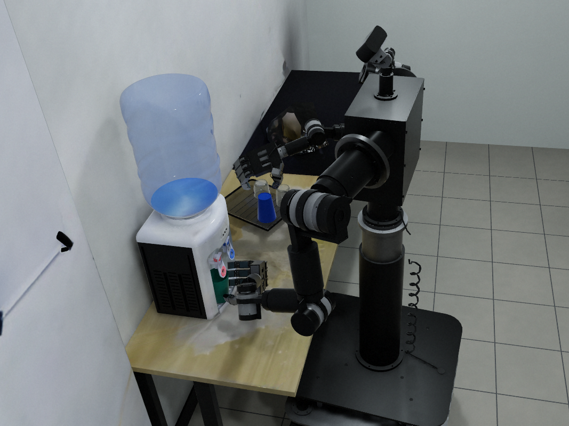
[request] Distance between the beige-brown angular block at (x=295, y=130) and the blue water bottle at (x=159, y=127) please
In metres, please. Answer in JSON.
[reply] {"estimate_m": 1.34}
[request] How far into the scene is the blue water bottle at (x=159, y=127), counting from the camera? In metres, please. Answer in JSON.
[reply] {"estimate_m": 1.70}
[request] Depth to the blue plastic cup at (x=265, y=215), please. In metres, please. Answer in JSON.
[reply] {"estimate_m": 2.51}
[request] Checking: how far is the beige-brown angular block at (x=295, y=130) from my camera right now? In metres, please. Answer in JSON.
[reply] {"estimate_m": 2.97}
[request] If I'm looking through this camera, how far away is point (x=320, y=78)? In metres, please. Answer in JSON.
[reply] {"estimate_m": 3.72}
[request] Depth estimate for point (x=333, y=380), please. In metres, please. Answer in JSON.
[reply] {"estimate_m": 2.28}
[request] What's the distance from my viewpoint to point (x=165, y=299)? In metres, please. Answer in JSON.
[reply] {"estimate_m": 2.11}
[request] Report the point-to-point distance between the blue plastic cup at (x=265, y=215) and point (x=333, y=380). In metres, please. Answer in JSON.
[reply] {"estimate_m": 0.72}
